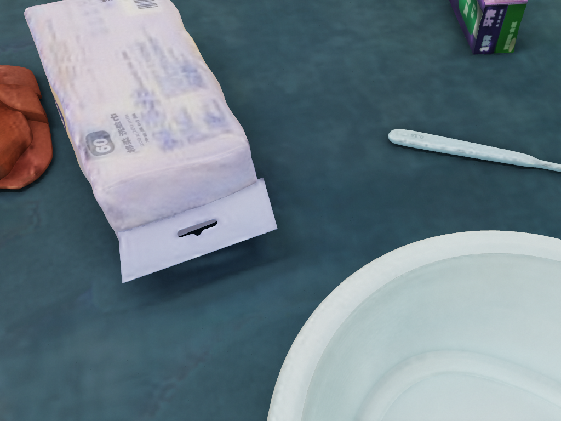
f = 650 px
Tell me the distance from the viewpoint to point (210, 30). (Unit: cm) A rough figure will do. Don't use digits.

sixty-two centimetres

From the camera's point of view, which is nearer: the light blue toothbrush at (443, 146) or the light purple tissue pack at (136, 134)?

the light purple tissue pack

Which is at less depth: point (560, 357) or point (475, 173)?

point (560, 357)

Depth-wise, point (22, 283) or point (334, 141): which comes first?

point (22, 283)

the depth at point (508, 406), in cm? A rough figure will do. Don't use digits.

forty centimetres

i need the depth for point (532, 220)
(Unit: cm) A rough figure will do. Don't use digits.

forty-nine centimetres

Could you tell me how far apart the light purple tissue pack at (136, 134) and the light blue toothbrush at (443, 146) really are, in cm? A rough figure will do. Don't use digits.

twenty-four centimetres

